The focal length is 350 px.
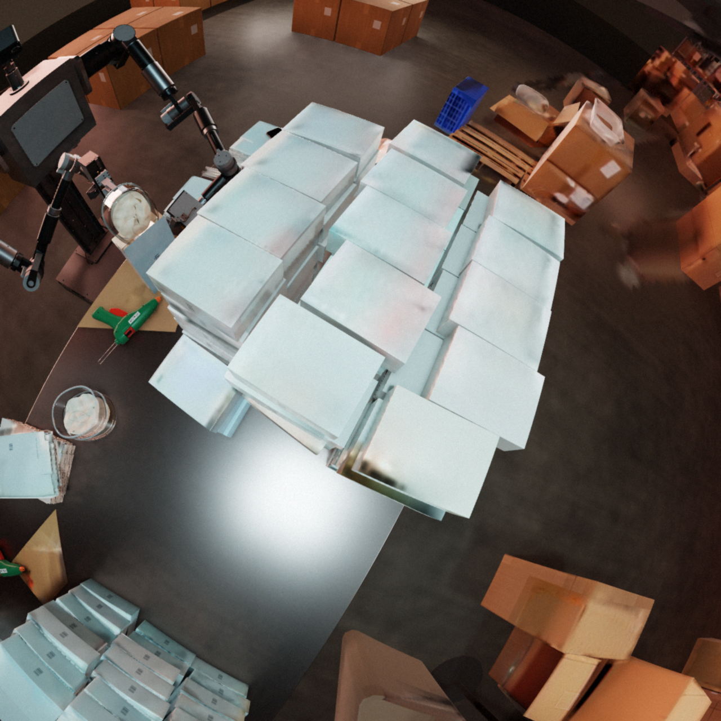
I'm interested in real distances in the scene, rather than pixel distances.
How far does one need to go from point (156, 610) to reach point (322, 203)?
43.25 inches

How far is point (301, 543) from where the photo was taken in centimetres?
82.7

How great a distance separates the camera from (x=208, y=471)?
0.837 metres

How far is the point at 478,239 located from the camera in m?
0.637

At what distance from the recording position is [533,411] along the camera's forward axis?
0.543 meters

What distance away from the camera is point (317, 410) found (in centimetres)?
48.3

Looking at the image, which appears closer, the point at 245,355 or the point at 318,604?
the point at 245,355

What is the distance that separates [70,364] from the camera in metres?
0.829

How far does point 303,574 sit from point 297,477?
268 millimetres

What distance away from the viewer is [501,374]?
550 millimetres

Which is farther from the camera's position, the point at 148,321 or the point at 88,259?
the point at 88,259

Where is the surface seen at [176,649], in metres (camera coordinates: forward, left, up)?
(0.634, 0.499, -0.783)

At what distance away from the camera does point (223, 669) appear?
66.9 centimetres

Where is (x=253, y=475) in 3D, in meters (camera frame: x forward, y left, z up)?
(0.857, 0.279, -0.299)

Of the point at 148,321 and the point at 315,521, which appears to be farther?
the point at 148,321

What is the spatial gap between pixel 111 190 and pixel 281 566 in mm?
1051

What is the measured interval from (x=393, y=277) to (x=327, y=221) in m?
0.201
